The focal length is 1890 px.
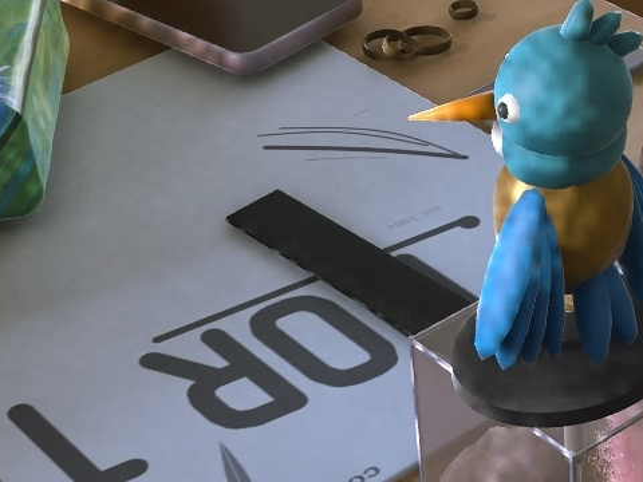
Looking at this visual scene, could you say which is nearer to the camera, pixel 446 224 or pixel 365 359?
pixel 365 359

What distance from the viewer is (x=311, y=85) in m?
0.826

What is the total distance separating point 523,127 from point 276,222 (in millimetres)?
298

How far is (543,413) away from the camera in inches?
18.64

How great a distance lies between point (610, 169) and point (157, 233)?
316 mm

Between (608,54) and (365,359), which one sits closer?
(608,54)

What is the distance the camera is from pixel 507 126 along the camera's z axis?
45.0 centimetres

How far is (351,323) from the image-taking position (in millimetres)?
684

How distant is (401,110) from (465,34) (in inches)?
2.92

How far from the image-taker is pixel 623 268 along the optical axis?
0.485 m

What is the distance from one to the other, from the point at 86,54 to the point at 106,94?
4.6 centimetres

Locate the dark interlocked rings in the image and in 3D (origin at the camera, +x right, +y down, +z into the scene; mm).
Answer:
(407, 46), at (38, -86, 839)

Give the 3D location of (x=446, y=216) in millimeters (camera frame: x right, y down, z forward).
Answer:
(49, -10, 734)

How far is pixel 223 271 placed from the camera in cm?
71.8

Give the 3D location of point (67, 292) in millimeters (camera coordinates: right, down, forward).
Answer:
(-96, 19, 716)

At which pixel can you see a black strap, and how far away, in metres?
[346, 273], 0.703 metres

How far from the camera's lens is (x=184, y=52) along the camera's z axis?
86.1 centimetres

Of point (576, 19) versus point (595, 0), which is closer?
point (576, 19)

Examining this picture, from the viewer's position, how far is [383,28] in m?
0.868
